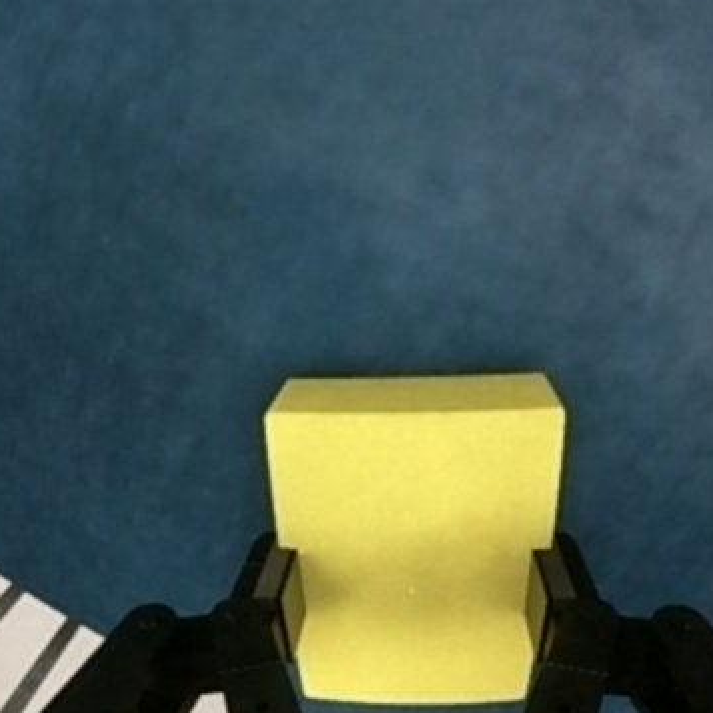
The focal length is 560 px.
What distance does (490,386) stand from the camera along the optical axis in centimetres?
13.2

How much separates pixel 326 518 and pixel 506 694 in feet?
0.271

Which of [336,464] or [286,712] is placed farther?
[336,464]

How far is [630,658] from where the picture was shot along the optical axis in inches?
3.71

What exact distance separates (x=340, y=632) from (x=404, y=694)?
32 millimetres

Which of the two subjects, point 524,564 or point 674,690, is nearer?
point 674,690

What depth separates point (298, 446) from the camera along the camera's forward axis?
125 mm

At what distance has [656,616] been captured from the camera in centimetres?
9.7

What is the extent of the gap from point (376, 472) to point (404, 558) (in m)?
0.025

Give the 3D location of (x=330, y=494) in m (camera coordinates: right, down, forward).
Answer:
(-0.006, 0.032, 0.128)

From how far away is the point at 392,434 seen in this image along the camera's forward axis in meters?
0.122

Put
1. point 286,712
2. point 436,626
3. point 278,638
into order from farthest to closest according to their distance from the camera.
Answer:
point 436,626 > point 278,638 > point 286,712

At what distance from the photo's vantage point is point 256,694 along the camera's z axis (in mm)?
83

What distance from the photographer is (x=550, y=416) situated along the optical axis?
0.117 m

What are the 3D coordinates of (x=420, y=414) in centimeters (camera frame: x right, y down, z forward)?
(1.4, 1.2, 12.0)

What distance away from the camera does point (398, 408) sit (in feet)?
0.404

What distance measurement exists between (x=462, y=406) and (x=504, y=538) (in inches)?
1.40
